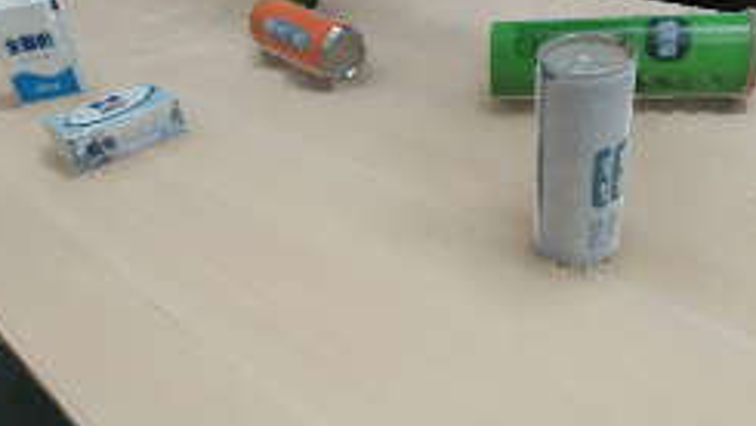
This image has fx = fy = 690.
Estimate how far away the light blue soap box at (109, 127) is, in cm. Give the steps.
Physical span ≈ 11.0 cm
Endpoints: (56, 148), (178, 102)
Span in pixels = √((178 − 56)² + (148 − 102)²) = 130 px
Distance = focal length × physical span ÷ span in pixels = 690 × 11.0 ÷ 130 = 58.4 cm
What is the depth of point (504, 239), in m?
0.46
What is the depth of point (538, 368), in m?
0.37
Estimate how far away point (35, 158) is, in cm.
62.3
